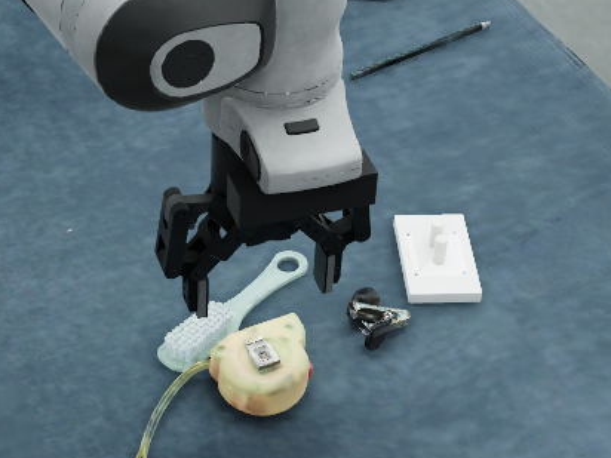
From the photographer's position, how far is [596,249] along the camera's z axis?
1.427 meters

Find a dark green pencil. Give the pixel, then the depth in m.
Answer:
(362, 71), 1.593 m

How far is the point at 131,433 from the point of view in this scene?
4.064 feet

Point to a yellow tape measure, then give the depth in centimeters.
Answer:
[279, 362], 124.9 centimeters

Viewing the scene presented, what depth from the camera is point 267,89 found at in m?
1.024

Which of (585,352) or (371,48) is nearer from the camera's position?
(585,352)

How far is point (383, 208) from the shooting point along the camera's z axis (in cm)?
145.2

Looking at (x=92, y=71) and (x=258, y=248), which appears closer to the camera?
(x=92, y=71)

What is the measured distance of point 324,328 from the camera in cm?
133.5

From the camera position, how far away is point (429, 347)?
1325 millimetres

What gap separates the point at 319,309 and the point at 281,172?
0.356m

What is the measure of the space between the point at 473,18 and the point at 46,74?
0.431 metres

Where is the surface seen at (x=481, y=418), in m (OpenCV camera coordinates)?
(0.132, 0.143, 1.270)

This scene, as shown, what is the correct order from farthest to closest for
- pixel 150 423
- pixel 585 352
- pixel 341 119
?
1. pixel 585 352
2. pixel 150 423
3. pixel 341 119

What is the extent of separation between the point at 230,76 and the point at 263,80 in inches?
1.93

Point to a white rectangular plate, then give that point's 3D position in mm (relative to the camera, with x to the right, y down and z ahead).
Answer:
(424, 270), at (98, 34, 1378)

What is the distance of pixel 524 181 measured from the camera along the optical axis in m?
1.492

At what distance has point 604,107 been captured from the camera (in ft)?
5.198

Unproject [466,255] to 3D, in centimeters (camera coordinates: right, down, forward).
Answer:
(13.3, 2.2, 139.5)

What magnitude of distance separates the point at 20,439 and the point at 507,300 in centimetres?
40.9
